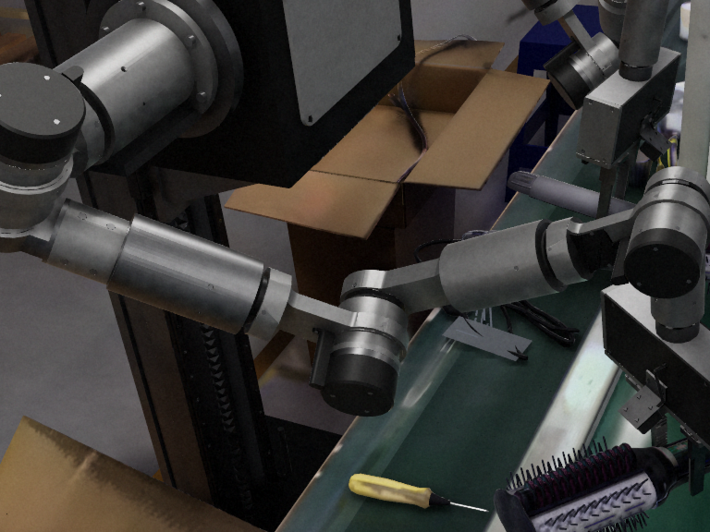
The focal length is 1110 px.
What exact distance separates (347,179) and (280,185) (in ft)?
3.58

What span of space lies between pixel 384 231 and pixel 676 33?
673 millimetres

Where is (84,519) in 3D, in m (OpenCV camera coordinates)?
(-0.327, 0.307, 1.350)

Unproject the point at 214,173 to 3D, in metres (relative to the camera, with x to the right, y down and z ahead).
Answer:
(-0.136, -0.090, 1.078)

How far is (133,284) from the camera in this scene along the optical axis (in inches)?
34.74

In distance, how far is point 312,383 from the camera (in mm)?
913

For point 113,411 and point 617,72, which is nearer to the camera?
point 617,72

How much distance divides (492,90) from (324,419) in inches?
31.13

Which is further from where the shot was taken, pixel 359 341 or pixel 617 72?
pixel 617 72

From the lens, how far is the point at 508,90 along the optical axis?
236.4 centimetres

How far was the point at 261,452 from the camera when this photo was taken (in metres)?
1.63

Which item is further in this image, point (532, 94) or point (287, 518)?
point (532, 94)

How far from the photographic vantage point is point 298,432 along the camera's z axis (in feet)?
6.08

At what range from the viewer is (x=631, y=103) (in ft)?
3.89

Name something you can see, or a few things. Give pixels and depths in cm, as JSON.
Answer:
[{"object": "yellow screwdriver", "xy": [389, 489], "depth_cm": 114.9}, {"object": "brush", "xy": [618, 497], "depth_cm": 96.4}, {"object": "cover shell", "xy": [520, 179], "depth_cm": 138.2}]

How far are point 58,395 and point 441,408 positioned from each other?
148.3 centimetres

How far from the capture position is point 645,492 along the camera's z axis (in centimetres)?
97.9

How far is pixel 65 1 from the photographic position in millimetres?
1146
